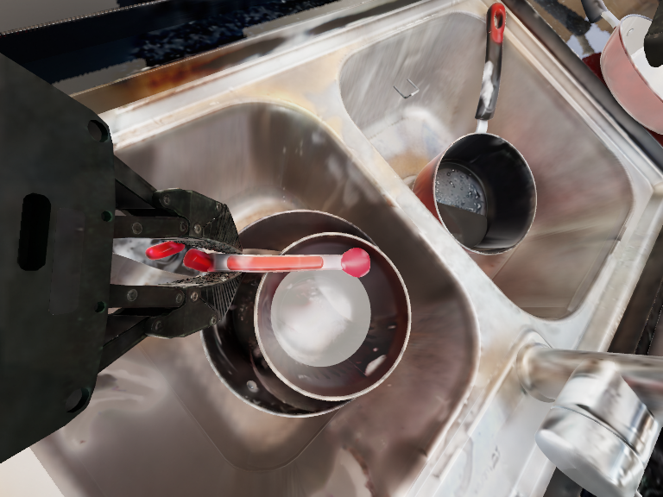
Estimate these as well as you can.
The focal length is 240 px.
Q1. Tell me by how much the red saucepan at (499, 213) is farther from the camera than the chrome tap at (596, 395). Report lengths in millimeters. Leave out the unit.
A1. 304

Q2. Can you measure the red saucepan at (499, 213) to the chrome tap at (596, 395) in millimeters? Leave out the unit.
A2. 373

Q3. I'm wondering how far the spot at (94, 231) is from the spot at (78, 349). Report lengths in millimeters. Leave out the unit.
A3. 30

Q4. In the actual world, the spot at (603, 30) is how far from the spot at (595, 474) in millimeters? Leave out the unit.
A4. 627

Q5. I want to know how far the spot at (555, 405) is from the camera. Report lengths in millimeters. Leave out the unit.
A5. 163

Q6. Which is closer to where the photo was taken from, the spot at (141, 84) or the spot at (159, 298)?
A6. spot at (159, 298)

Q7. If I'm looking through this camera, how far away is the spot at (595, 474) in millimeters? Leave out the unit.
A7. 134

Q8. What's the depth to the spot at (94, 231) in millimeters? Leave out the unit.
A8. 64

